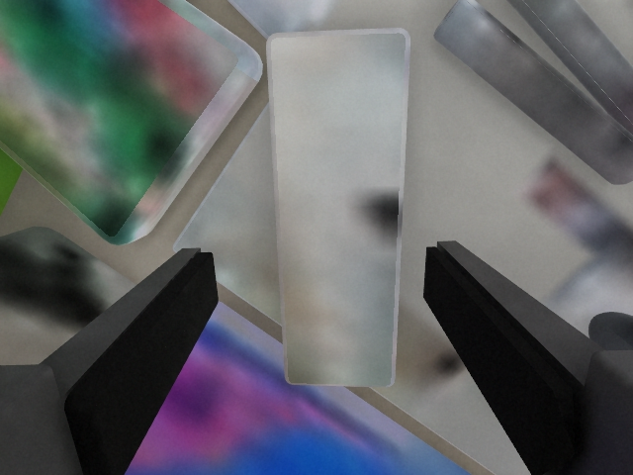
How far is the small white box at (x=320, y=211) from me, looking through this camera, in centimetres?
Estimated at 10.2cm.
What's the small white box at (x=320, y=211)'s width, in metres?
Looks like 0.035m.
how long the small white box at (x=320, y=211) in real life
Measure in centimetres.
Roughly 10.2cm at its longest.
